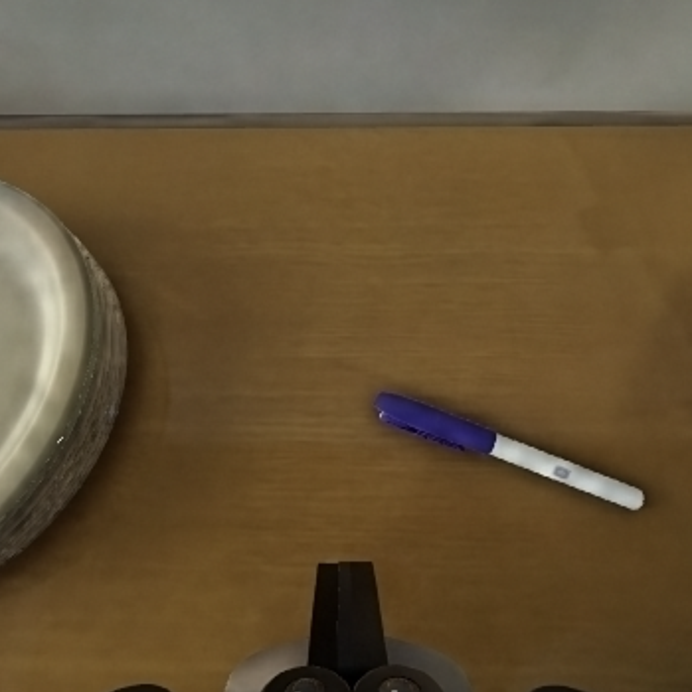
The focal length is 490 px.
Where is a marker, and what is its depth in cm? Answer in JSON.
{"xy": [590, 477], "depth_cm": 24.0}
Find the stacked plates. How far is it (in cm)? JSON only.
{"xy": [50, 505], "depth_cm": 22.3}
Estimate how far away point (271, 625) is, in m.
0.23
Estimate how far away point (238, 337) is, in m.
0.28
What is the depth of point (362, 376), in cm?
27.3
